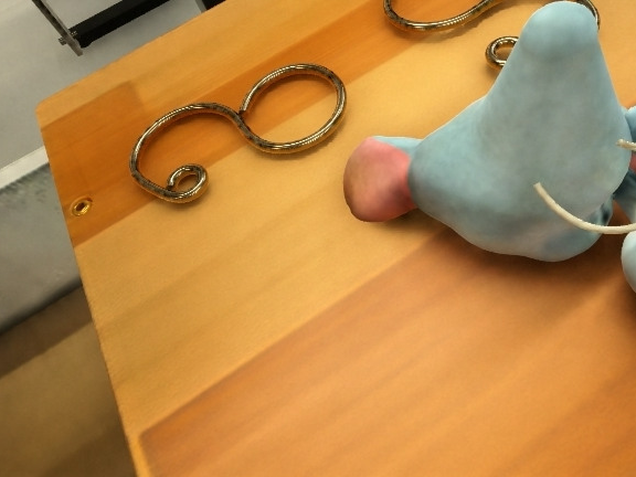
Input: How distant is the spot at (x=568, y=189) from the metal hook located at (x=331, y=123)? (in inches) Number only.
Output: 2.8
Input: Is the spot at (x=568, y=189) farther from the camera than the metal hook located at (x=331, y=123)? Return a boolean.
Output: false
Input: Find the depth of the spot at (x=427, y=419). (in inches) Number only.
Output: 3.4
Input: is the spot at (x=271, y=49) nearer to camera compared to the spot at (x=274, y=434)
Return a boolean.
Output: false
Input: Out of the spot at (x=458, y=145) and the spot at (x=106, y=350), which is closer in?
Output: spot at (x=458, y=145)
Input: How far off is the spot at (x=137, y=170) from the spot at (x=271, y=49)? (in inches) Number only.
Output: 2.5
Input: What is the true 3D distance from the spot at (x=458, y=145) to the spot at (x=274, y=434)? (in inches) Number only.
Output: 2.7
